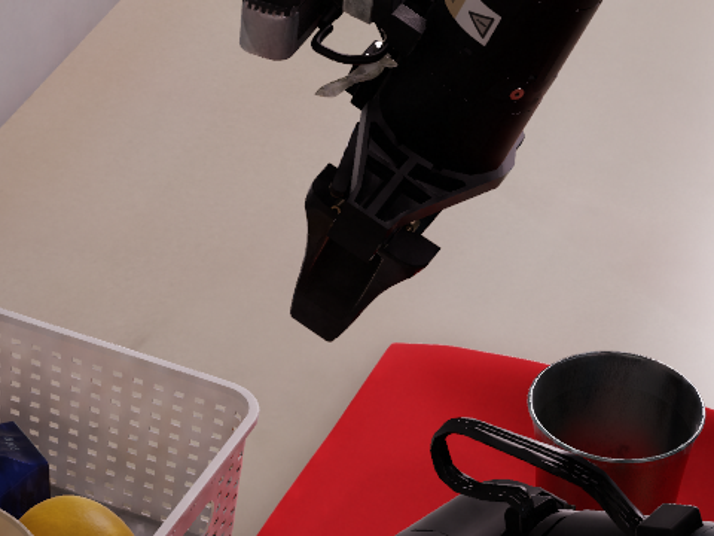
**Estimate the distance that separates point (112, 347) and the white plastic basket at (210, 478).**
The distance from point (112, 347) to the white plastic basket at (210, 478) is 0.10 m.

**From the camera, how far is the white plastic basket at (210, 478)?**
The camera is separated from the white plastic basket at (210, 478) by 1.56 m.

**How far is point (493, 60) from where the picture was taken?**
In camera coordinates, point (493, 60) has a depth of 1.44 m.

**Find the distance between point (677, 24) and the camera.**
In this image, the depth of point (677, 24) is roughly 2.03 m.

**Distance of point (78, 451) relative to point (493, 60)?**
The segment joining point (493, 60) and point (78, 451) has a length of 0.33 m.

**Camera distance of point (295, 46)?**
The estimated depth of point (295, 46) from the camera is 1.46 m.

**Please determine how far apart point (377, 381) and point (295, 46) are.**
Taking depth into account, point (377, 381) and point (295, 46) are 0.31 m apart.

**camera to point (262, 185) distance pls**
In this image, the depth of point (262, 185) is roughly 1.89 m.

